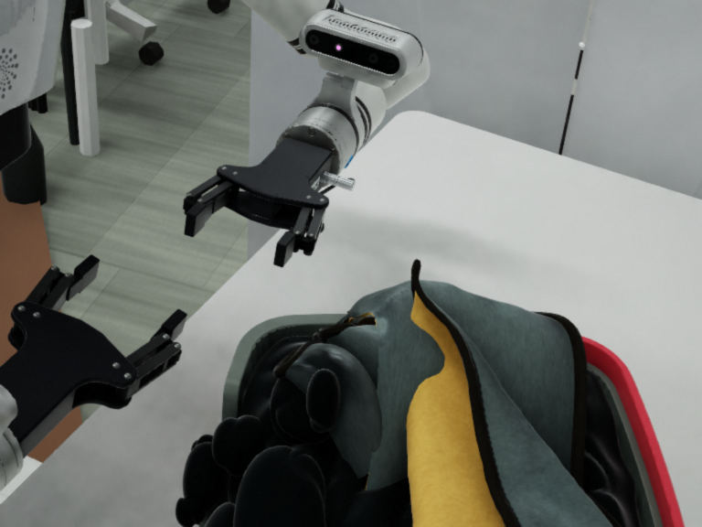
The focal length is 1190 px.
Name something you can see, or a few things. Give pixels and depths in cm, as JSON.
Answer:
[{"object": "grey-blue cloth", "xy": [366, 358], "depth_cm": 70.4}]

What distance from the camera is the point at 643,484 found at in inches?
28.24

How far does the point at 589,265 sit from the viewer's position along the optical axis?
1.200 meters

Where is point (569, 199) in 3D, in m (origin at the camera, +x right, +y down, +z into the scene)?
(0.238, -0.069, 1.293)

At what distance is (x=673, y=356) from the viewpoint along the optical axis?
43.24 inches

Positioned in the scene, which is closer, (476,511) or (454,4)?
(476,511)

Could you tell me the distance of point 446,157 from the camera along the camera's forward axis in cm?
134.2

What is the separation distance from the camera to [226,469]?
28.25 inches

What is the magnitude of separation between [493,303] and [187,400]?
0.371 meters

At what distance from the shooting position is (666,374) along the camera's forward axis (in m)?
1.077

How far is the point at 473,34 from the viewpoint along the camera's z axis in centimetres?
135.1

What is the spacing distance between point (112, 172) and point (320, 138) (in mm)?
1706

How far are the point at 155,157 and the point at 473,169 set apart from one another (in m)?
1.444

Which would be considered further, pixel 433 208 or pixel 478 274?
pixel 433 208

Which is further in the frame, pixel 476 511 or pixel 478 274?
pixel 478 274

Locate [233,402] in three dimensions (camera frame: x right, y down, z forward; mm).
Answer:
(-73, 87, 744)

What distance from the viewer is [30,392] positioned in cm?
69.5

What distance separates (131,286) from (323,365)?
1636 mm
